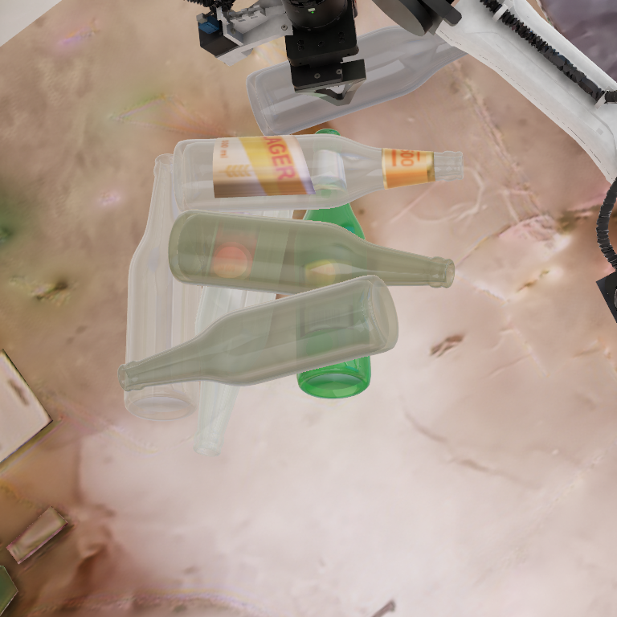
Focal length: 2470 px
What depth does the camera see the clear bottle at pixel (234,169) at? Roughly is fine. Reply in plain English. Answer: Looking through the camera, the clear bottle at pixel (234,169) is about 2.3 m away.
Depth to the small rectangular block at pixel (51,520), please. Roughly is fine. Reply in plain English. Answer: The range from the camera to the small rectangular block at pixel (51,520) is 2.4 m.
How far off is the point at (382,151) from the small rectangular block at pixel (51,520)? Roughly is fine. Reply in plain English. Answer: The direct distance between the small rectangular block at pixel (51,520) and the point at (382,151) works out to 0.5 m.
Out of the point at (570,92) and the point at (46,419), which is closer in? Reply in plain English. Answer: The point at (570,92) and the point at (46,419) differ in depth, and the closer of them is the point at (570,92).
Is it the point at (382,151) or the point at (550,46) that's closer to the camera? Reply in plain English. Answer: Weighing the point at (382,151) against the point at (550,46) for camera distance, the nearer is the point at (550,46).
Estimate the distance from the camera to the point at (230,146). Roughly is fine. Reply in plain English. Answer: The scene depth at the point at (230,146) is 2.3 m.
